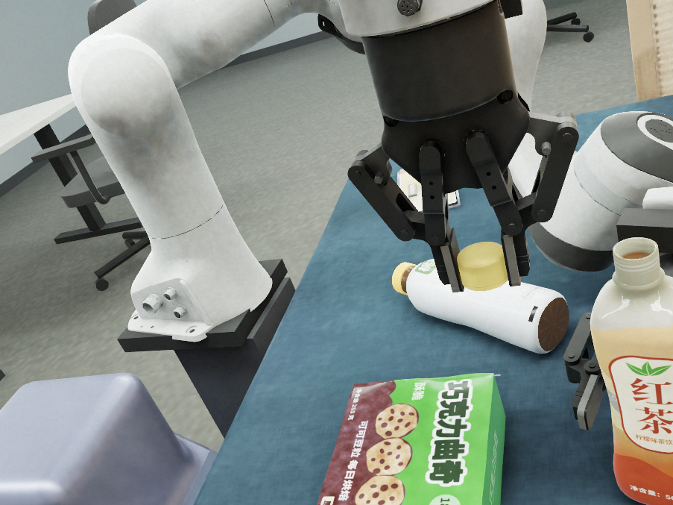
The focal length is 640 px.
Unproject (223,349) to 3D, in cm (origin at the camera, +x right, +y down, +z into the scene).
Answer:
(-15.6, 13.4, 89.3)

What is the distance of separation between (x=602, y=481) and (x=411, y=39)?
1.297ft

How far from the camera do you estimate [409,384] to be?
60.2cm

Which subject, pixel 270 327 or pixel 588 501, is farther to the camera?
pixel 270 327

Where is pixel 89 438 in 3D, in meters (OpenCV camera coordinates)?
(-0.287, 0.217, 0.751)

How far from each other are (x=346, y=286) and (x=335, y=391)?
0.210 meters

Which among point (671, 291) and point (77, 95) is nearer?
point (671, 291)

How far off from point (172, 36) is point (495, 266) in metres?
0.557

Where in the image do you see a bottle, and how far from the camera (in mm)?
[642, 330], 396 mm

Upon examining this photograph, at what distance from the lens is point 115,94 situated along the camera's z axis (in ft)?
2.184

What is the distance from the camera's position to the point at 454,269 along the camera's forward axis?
0.405 m

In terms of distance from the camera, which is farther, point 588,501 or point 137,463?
point 137,463

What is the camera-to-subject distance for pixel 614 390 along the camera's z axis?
1.439 feet

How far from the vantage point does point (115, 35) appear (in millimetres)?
731

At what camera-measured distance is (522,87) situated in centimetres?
71.6

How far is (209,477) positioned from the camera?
0.665 m

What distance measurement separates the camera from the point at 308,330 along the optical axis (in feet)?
2.730

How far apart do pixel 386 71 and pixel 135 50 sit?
0.436 m
